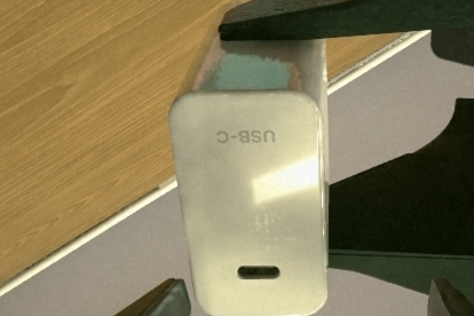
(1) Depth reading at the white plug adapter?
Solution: 5.4 inches
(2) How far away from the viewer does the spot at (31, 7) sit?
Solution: 15.7 inches
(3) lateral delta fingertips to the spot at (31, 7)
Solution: 6.6 inches left
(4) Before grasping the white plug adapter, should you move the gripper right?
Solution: no
